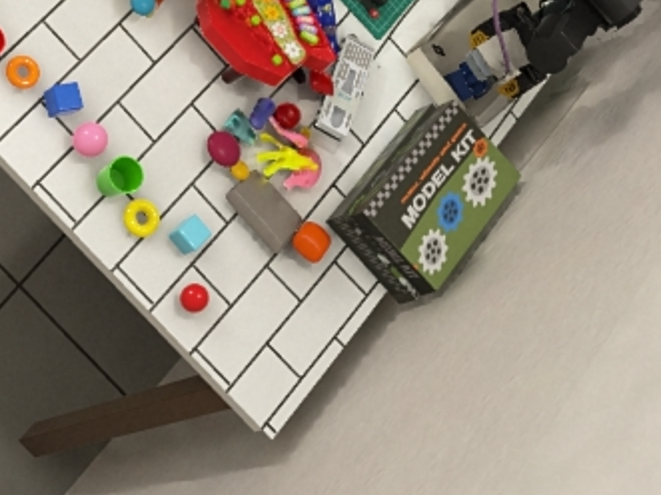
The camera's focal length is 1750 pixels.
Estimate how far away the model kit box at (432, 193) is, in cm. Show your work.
True span ≈ 15.1 cm
Edge pixels: (392, 161), (479, 231)
Span in pixels = √((479 − 392)² + (231 − 161)²) = 112 px
Depth = focal length × true span / span in pixels = 1750 × 15.1 / 112 = 235.9 cm
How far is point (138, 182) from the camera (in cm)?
212.9
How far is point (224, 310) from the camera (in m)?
2.189
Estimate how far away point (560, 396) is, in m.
1.783
